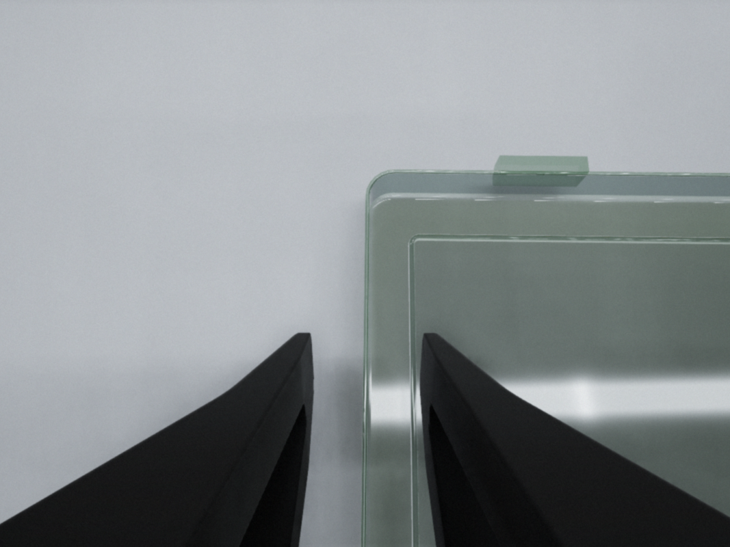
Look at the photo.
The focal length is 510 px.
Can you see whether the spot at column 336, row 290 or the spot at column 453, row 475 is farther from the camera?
The spot at column 336, row 290
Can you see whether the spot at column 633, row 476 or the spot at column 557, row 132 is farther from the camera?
The spot at column 557, row 132
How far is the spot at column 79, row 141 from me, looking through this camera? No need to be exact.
5 inches
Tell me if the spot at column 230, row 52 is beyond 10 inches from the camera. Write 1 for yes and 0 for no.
0
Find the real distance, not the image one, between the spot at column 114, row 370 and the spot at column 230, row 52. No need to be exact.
3 inches
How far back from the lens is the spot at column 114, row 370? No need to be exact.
5 inches
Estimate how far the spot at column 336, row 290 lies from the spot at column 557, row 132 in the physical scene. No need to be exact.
3 inches
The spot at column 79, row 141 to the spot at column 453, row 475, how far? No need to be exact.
5 inches
